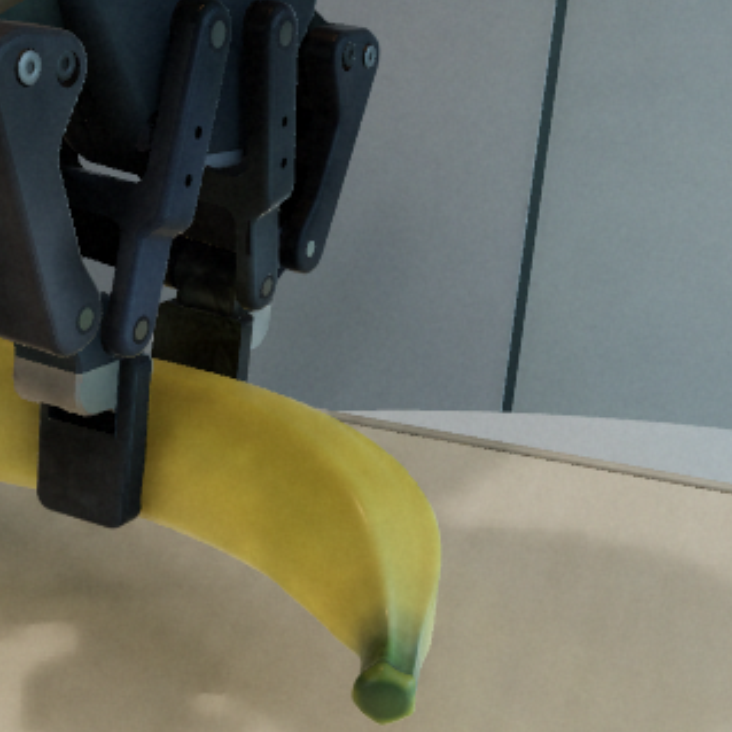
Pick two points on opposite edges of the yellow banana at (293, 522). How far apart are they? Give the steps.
Actual size ≈ 3.6 cm
Edges: (252, 569), (368, 438)
Size in pixels = sqrt((368 - 252)^2 + (569 - 438)^2) = 175 px
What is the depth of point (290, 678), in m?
0.268
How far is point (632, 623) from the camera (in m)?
0.309
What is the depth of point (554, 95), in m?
1.200
